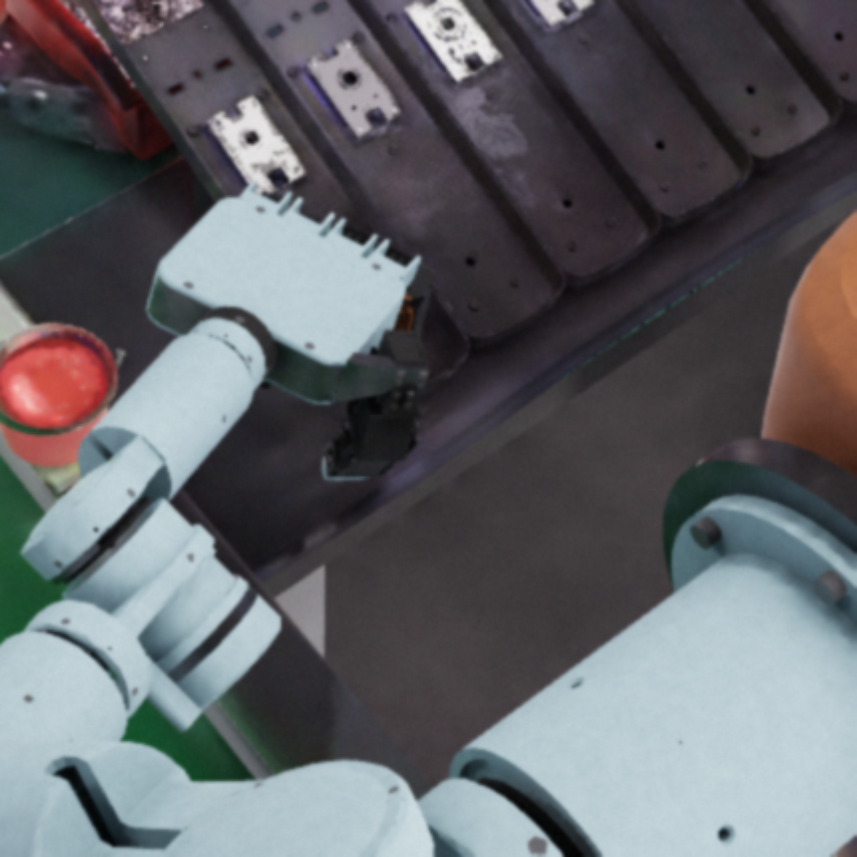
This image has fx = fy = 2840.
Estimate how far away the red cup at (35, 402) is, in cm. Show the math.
True size: about 7.5 cm
Endpoints: (8, 446), (81, 328)
Apparent size = sqrt((81 - 8)^2 + (446 - 328)^2) = 139 px
Depth = focal length * true size / apparent size = 2840 * 7.5 / 139 = 153.2 cm
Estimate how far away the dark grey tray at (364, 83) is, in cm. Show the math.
True size: about 6.7 cm
Endpoints: (314, 118), (406, 54)
Apparent size = sqrt((406 - 314)^2 + (118 - 54)^2) = 112 px
Depth = focal length * true size / apparent size = 2840 * 6.7 / 112 = 169.9 cm
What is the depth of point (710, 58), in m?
1.730
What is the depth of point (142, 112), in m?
1.689
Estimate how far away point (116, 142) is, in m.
1.709
